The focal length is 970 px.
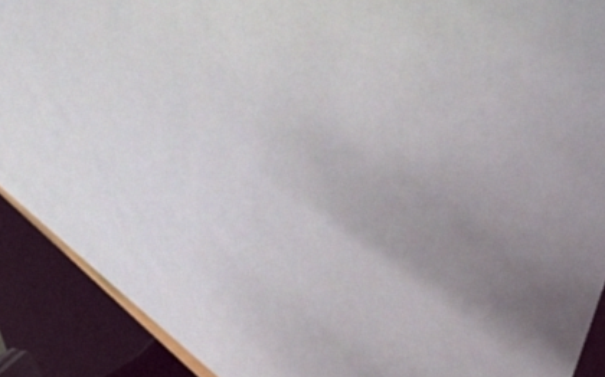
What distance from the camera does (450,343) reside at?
0.502ft

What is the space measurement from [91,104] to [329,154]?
0.074 meters

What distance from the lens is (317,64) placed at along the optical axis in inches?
5.82

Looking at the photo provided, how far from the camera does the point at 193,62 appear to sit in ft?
0.568

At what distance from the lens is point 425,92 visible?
133 millimetres

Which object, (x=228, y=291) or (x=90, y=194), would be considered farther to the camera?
(x=90, y=194)

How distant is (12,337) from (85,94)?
0.865m

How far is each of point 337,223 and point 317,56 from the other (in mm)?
30

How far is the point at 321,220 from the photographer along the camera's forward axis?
0.540ft

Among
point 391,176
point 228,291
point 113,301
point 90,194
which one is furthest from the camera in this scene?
point 113,301

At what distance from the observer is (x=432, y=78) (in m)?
0.131

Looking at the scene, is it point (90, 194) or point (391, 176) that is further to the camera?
point (90, 194)

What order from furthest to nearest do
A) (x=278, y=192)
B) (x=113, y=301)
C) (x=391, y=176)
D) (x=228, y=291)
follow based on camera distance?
(x=113, y=301)
(x=228, y=291)
(x=278, y=192)
(x=391, y=176)

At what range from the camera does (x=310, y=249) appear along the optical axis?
171 millimetres

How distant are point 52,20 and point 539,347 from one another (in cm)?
12.4

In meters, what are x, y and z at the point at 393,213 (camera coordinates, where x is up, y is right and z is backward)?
(-0.004, 0.014, -0.150)

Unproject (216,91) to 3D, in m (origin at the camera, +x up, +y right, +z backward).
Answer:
(0.017, -0.015, -0.172)

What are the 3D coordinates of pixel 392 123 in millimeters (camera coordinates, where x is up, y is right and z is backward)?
(10, 13, -141)

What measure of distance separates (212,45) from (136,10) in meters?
0.022

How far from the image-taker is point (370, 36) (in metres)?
0.137

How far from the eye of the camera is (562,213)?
12.4 cm

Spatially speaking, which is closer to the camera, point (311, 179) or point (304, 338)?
point (311, 179)
